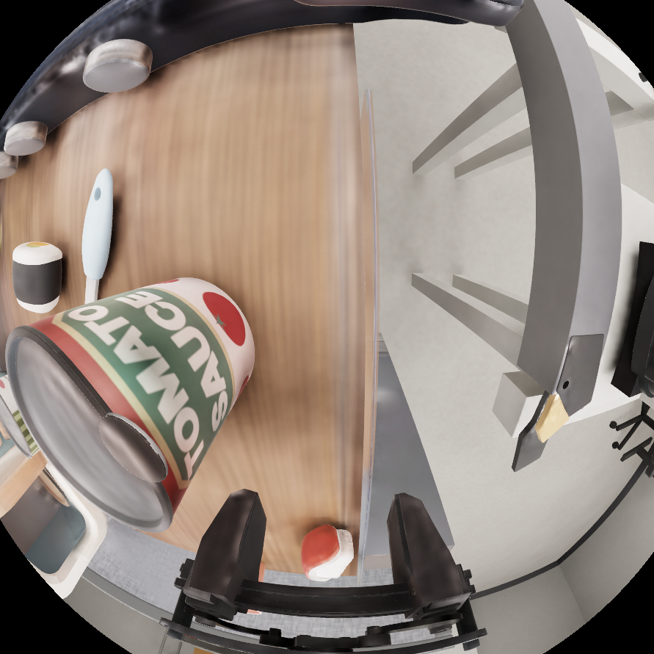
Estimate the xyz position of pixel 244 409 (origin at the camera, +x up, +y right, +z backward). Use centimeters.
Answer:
(-3.9, -3.9, -12.0)

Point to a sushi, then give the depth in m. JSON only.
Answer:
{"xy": [39, 295], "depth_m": 0.082}

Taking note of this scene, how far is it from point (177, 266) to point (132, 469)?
85 millimetres

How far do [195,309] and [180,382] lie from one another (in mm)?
29

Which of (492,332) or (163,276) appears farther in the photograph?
(492,332)

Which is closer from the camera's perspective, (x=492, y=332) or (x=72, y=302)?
(x=72, y=302)

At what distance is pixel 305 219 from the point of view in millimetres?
92

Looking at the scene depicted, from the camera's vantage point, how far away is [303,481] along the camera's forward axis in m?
0.134

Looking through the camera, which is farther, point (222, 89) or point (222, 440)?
point (222, 440)

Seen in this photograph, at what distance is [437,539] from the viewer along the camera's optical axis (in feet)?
0.215

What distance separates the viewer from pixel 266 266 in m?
0.098

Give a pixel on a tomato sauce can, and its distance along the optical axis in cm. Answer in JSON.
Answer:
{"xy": [170, 347], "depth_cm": 5.8}

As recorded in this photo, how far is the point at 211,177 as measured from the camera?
8.7 cm

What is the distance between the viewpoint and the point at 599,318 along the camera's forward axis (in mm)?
92

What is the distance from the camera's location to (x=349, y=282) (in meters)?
0.098

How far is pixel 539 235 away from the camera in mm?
115

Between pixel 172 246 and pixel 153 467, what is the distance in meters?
0.091

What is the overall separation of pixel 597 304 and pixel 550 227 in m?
0.049

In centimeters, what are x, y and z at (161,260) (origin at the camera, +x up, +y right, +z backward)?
(2.8, -7.1, -9.9)
